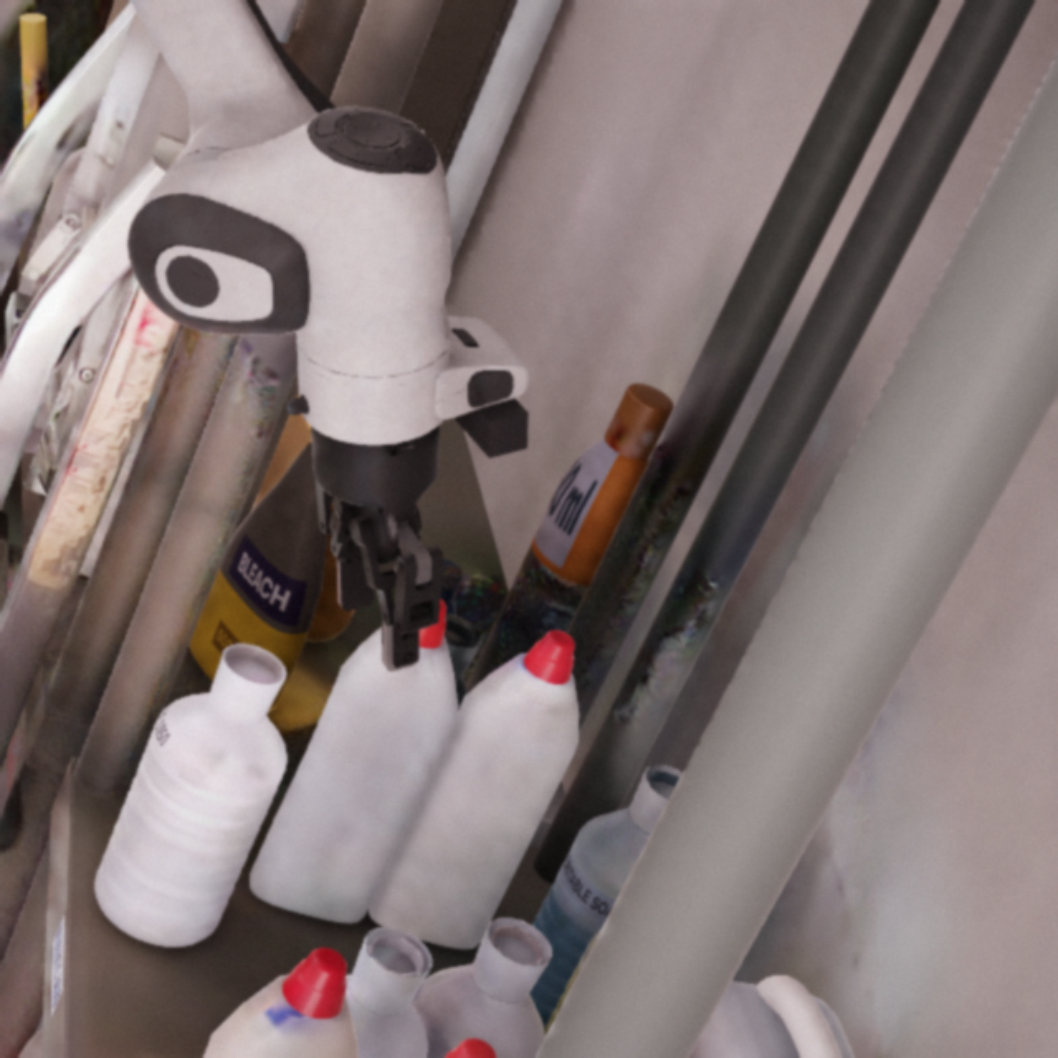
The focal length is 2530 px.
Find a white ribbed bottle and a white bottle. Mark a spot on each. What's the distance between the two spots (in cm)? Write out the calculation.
White ribbed bottle: pixel (159, 832), depth ≈ 167.4 cm
White bottle: pixel (328, 794), depth ≈ 175.3 cm
Gap across the image ≈ 10.7 cm
Depth gap = 175.3 - 167.4 = 7.9 cm
Straight-line distance = √(gap across the image² + depth gap²) = √(10.7² + 7.9²) = 13.3 cm
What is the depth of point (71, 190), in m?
1.957
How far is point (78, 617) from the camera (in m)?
1.867
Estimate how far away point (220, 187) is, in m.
1.383
